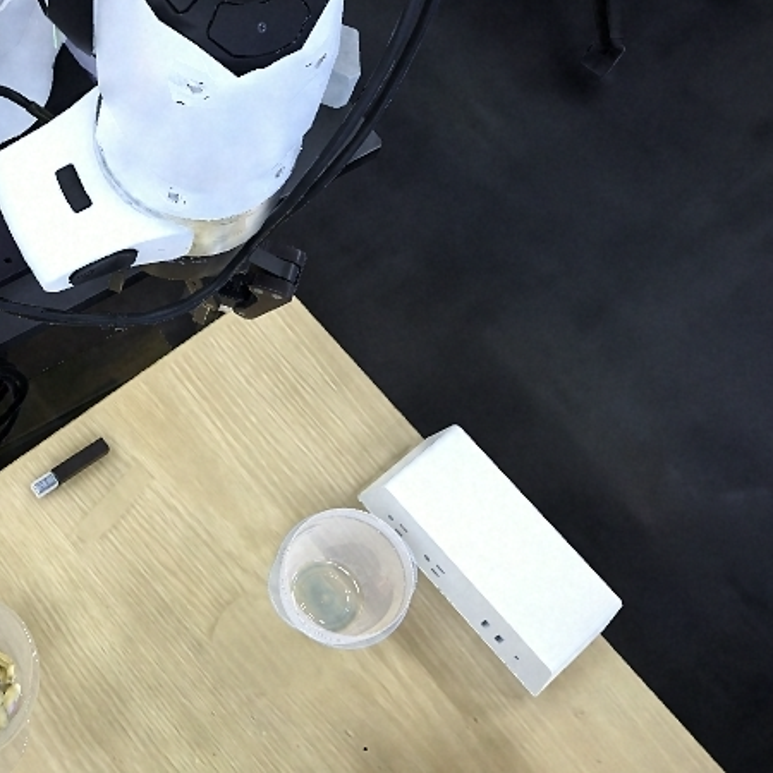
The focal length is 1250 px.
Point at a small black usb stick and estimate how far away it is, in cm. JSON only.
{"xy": [42, 488], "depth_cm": 87.3}
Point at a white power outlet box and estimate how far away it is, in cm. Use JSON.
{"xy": [464, 493], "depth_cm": 87.3}
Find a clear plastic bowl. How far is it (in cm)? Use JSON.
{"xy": [365, 596], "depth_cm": 88.5}
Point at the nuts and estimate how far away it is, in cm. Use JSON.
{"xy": [0, 703], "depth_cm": 69.7}
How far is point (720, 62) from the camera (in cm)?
216.8
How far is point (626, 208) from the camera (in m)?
2.00
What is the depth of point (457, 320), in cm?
186.9
